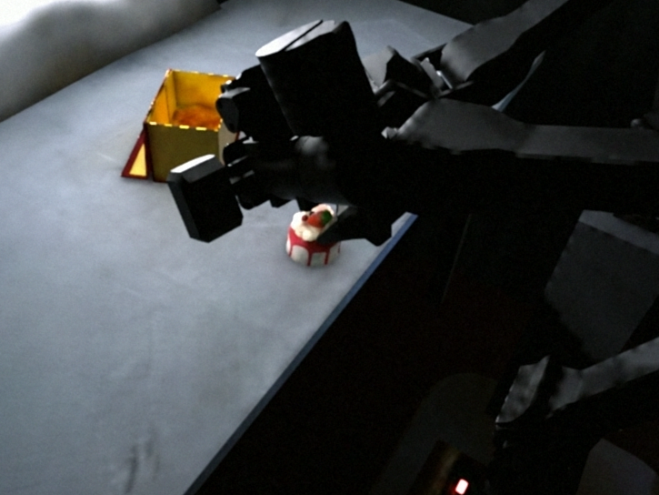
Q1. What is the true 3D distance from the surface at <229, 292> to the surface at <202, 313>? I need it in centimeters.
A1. 4.3 cm

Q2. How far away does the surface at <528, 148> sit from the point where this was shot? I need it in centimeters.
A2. 37.3 cm

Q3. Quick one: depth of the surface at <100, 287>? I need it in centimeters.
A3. 74.9 cm

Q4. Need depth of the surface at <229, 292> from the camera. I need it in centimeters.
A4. 76.0 cm

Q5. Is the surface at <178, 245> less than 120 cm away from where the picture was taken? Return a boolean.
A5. True

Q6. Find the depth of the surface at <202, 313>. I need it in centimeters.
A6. 73.5 cm

